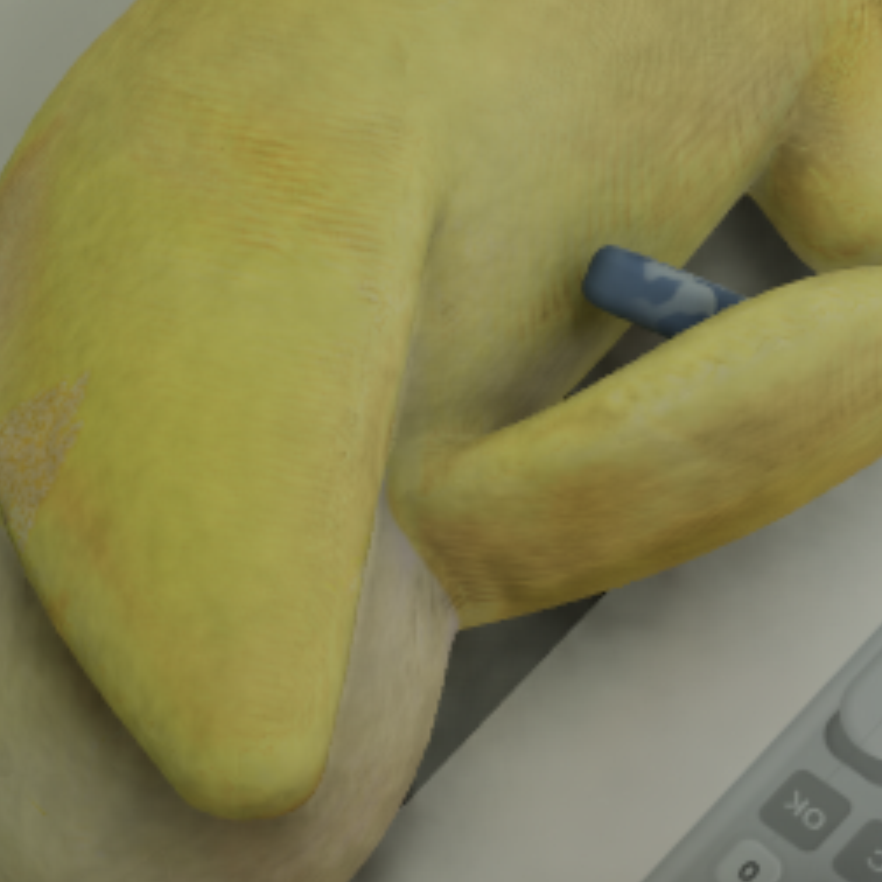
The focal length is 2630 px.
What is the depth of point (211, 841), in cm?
20.9
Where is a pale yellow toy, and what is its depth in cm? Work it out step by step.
Position in the image: (365, 204)
Opposite edges: (106, 28), (563, 601)
Size in the image = sqrt((563 - 106)^2 + (601 - 28)^2) = 733 px
True size: about 6.0 cm
Depth = focal length * true size / size in the image = 2630 * 6.0 / 733 = 21.5 cm
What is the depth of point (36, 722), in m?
0.21
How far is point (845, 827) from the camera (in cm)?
23.6
